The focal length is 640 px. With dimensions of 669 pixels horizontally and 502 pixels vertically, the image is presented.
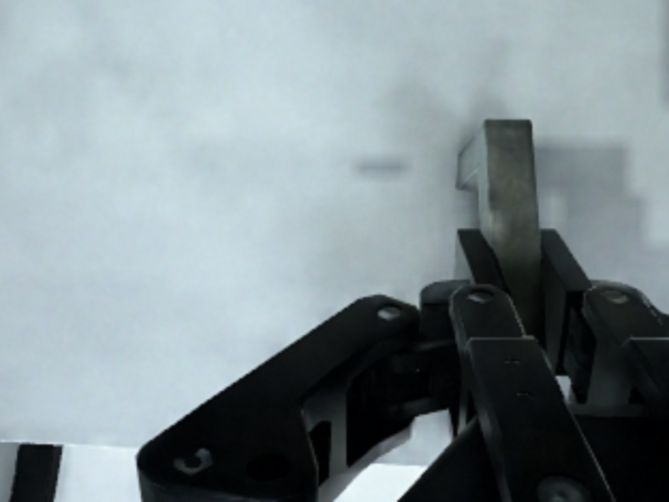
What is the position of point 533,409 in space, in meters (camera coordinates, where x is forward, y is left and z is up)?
(0.084, -0.027, -0.021)

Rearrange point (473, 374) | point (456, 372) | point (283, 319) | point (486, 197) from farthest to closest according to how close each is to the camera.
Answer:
point (283, 319), point (486, 197), point (456, 372), point (473, 374)

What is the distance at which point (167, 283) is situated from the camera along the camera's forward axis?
0.588 feet

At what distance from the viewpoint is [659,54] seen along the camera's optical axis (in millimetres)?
193

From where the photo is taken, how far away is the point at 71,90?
18.8 cm

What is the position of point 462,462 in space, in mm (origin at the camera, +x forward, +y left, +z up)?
(86, -17, -29)

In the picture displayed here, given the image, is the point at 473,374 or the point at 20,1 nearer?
the point at 473,374

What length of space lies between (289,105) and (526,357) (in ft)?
0.386

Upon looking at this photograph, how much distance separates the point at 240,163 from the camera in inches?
7.29

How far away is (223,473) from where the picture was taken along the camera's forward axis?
82mm

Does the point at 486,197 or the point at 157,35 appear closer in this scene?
the point at 486,197

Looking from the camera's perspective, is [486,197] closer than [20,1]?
Yes

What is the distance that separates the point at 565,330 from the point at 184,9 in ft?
0.465

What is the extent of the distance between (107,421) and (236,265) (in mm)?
52

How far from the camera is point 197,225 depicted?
0.182m

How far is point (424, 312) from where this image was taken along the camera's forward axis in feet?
0.425

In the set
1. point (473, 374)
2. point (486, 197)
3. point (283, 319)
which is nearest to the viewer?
point (473, 374)

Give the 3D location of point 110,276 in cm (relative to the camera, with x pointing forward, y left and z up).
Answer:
(17.9, 6.1, -0.7)

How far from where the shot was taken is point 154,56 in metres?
0.190

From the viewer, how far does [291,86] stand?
189 millimetres

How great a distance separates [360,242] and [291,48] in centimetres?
6.2

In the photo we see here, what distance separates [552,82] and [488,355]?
0.407ft

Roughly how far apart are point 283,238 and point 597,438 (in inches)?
4.35
